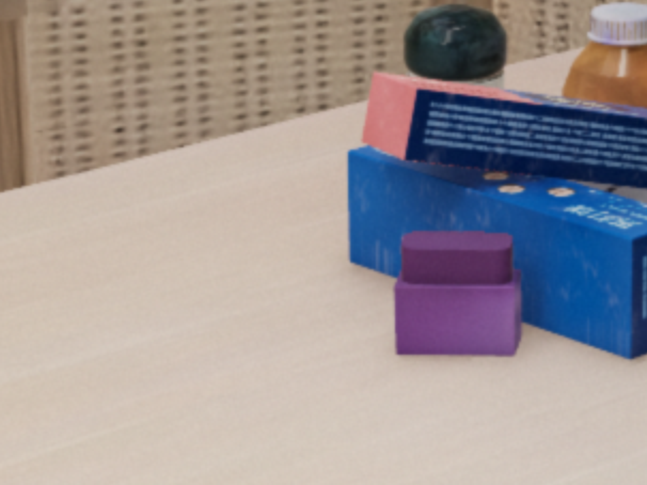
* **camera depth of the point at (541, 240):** 5.0 feet
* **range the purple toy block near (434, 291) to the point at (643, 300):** 0.3 feet
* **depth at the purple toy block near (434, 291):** 4.9 feet
